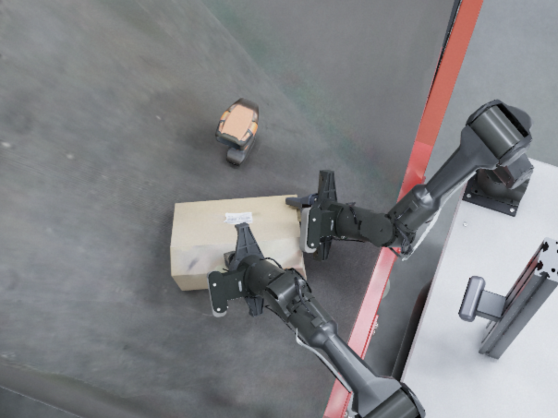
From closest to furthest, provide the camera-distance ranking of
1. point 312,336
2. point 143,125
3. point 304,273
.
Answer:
point 312,336 < point 304,273 < point 143,125

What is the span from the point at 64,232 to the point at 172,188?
218 mm

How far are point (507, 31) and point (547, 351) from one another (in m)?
1.227

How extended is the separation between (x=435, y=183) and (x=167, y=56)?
66.3 centimetres

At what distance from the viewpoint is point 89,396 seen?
267.6 cm

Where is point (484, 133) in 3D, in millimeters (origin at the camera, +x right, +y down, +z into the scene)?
(337, -124, 2424)

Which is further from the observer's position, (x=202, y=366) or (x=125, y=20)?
(x=125, y=20)

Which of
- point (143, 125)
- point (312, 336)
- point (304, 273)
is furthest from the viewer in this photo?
point (143, 125)

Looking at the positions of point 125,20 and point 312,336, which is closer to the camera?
point 312,336

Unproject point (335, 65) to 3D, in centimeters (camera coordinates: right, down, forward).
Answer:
(11.0, -27.7, 285.9)

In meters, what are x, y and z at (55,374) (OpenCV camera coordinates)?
(-0.406, 0.301, 2.684)

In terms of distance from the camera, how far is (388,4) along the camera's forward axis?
2.897 meters

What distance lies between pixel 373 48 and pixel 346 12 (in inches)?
3.58

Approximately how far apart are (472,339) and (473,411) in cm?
13.5

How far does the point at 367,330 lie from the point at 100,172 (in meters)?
0.585

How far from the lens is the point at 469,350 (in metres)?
2.757

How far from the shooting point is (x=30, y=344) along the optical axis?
8.851ft

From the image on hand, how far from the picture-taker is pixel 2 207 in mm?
2768

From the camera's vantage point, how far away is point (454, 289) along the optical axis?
9.152 ft

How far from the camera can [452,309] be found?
9.117 ft

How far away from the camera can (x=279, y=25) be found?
2.880m

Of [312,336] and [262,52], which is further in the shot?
[262,52]

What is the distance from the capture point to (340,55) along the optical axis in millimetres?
2865
